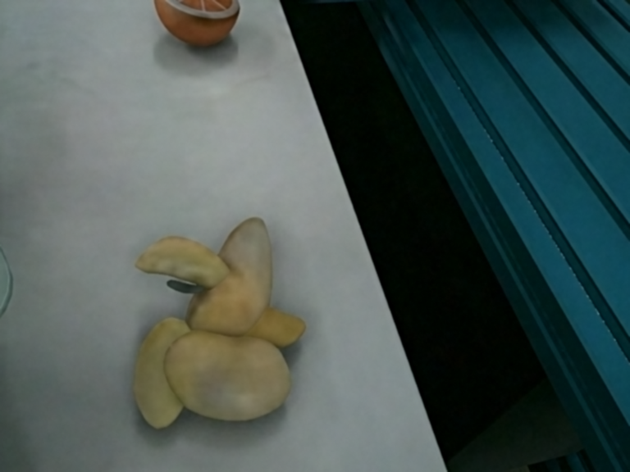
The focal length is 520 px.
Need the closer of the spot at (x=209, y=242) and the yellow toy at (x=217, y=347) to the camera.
Pretty sure it's the yellow toy at (x=217, y=347).
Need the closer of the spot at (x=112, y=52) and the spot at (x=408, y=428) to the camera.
Pretty sure it's the spot at (x=408, y=428).
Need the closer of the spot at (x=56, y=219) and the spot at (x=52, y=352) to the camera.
Pretty sure it's the spot at (x=52, y=352).
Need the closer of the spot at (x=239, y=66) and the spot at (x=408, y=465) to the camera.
Pretty sure it's the spot at (x=408, y=465).
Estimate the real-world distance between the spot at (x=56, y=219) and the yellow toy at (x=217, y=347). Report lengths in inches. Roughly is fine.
roughly 5 in
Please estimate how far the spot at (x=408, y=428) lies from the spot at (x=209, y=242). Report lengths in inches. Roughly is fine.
Just about 5 in.
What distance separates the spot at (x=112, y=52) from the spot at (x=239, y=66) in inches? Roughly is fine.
I'd say 4 in.
